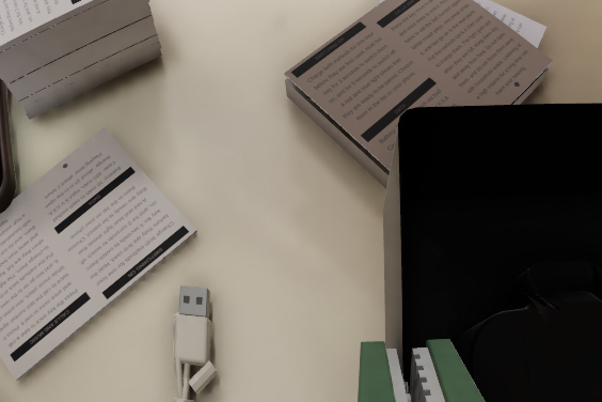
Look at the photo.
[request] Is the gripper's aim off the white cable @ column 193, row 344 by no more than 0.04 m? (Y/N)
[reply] N
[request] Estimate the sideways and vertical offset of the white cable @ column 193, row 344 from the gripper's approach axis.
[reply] left by 0.057 m, then down by 0.020 m
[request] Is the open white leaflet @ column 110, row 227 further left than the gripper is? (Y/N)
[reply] Y
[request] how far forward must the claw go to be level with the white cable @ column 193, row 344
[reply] 0.058 m
